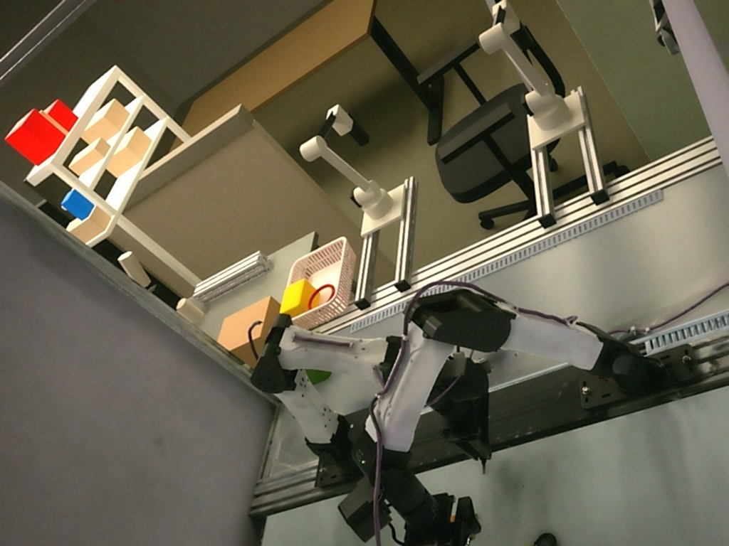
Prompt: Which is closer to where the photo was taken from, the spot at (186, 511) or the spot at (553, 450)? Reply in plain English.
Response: I'd say the spot at (553, 450).

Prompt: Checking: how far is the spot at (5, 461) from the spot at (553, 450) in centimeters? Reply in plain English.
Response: That's roughly 95 cm.

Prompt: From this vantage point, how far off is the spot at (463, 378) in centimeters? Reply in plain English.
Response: It's about 116 cm away.

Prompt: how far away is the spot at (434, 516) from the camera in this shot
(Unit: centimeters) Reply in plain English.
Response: It's roughly 112 cm from the lens.

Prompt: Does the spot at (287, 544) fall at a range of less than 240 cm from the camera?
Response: yes

